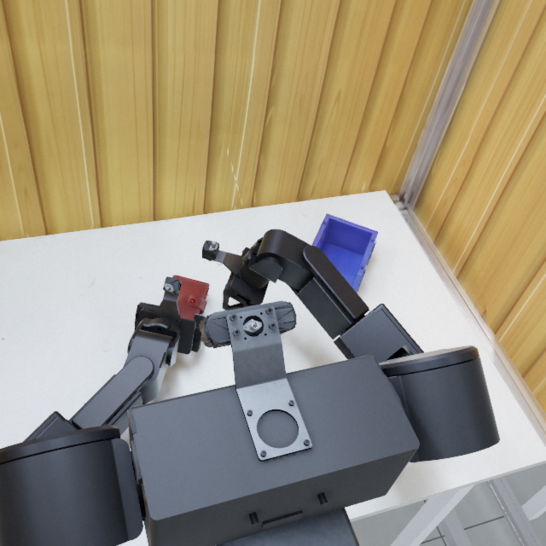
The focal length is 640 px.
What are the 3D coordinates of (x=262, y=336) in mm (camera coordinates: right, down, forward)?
(-10, 62, 628)

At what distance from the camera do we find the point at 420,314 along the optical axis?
4.505 ft

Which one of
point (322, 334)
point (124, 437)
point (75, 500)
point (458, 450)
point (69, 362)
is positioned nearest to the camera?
point (75, 500)

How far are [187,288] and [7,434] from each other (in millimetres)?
418

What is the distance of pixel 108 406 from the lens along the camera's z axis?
37.85 inches

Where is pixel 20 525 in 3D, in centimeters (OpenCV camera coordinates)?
(-21.2, 21.1, 53.6)

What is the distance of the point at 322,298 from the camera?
1.075m

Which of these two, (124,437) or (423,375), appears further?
(124,437)

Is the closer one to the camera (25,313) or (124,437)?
(124,437)

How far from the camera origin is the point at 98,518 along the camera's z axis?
1.802 feet

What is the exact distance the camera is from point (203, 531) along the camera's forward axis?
23.43 inches

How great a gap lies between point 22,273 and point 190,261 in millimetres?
342

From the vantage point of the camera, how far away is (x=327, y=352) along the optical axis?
1.275 meters

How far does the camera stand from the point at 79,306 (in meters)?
1.268

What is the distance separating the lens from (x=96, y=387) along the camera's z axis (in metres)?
1.158

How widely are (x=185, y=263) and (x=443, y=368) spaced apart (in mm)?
813

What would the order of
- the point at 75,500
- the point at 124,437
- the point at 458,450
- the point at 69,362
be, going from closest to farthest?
the point at 75,500
the point at 458,450
the point at 124,437
the point at 69,362

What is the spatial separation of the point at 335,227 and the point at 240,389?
85.3 centimetres

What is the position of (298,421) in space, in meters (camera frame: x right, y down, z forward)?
(0.024, 0.142, 0.610)

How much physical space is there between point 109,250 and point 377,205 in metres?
0.655

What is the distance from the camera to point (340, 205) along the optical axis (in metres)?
1.566

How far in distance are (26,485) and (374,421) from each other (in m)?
0.320

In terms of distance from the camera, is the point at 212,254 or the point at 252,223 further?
the point at 252,223
